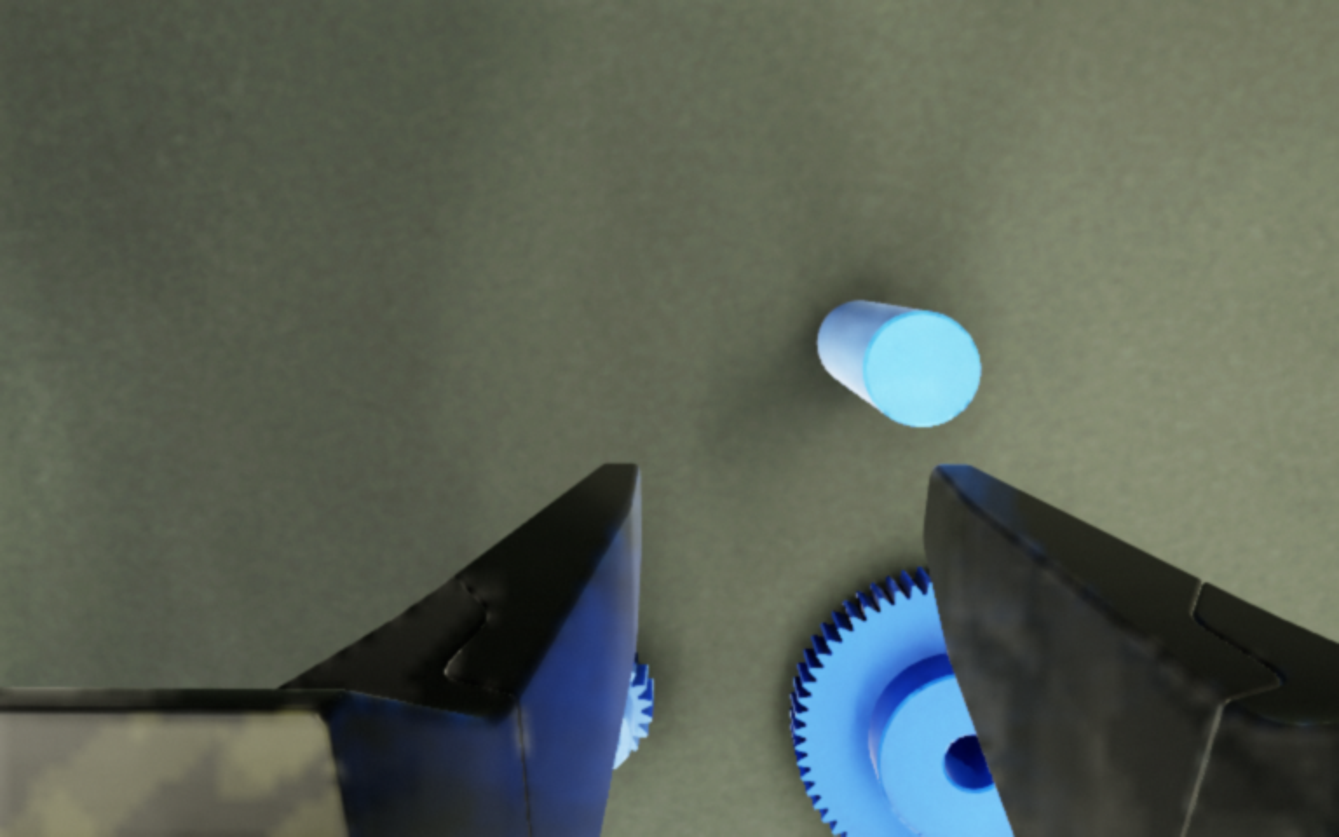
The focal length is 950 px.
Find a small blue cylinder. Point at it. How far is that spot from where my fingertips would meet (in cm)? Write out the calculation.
Where the fingertips would meet: pixel (782, 507), depth ~ 11.0 cm
Small blue cylinder: pixel (935, 381), depth ~ 13.2 cm
Forward = object depth - fingertip depth = 13.2 - 11.0 = 2.2 cm
Right of the fingertips ~ 2.4 cm
Down from the fingertips ~ -1.5 cm
Straight-line distance = sqrt(forward**2 + right**2 + down**2) = sqrt(2.2**2 + 2.4**2 + (-1.5)**2) = 3.6 cm
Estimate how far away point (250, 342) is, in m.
0.184
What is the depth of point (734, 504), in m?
0.187
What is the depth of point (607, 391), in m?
0.184
